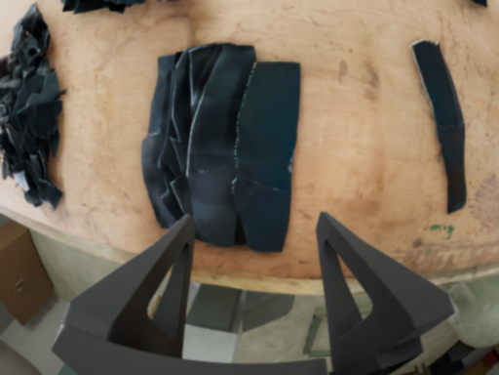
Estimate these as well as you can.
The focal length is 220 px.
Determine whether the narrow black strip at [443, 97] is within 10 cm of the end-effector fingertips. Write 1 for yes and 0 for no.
0
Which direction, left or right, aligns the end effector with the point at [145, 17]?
Left
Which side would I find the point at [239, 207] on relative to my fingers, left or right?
Left
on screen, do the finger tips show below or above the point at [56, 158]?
Below
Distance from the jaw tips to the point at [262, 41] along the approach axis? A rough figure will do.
About 14 cm
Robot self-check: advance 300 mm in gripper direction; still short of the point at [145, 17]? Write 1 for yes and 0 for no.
0
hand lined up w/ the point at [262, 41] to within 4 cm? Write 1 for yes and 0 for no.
0
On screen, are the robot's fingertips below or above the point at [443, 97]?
Below
